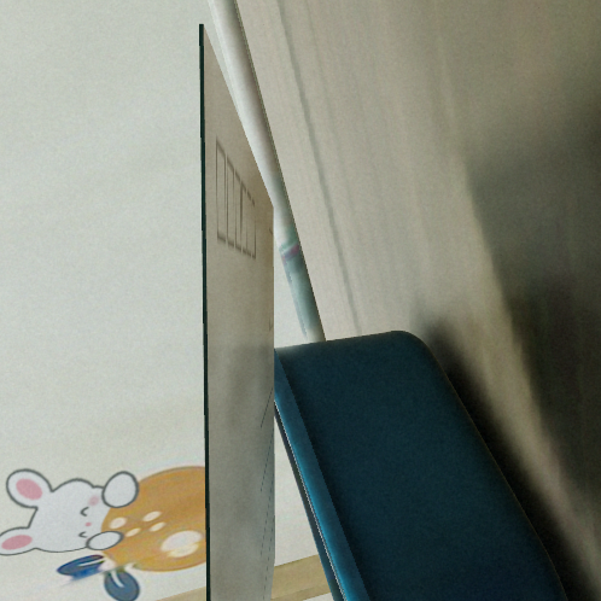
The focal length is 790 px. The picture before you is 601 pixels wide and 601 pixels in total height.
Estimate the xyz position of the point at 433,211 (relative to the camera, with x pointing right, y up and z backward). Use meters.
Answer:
(0.041, 0.027, -0.243)

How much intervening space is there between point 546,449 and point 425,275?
8.4cm

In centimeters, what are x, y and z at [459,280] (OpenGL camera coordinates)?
(4.8, 0.6, -24.0)

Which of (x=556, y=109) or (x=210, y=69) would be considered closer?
(x=210, y=69)

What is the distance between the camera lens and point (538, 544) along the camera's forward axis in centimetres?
22.8

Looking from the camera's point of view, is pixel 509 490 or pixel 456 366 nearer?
pixel 509 490

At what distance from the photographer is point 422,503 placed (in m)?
0.235

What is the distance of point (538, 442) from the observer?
0.707 feet

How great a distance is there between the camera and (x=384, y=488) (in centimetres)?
23.9

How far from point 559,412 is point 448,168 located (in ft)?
0.236

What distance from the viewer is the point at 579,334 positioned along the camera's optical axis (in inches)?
6.64

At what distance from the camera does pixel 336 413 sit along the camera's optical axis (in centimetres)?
25.8

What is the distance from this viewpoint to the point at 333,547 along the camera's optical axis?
0.221 metres

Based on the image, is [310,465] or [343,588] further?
[310,465]

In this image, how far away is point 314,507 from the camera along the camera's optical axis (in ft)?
0.758

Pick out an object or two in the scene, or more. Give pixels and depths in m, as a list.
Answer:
- dark blue plastic tray [420, 534]: 0.227 m

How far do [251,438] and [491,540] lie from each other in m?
0.136

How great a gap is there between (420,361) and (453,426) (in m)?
0.030
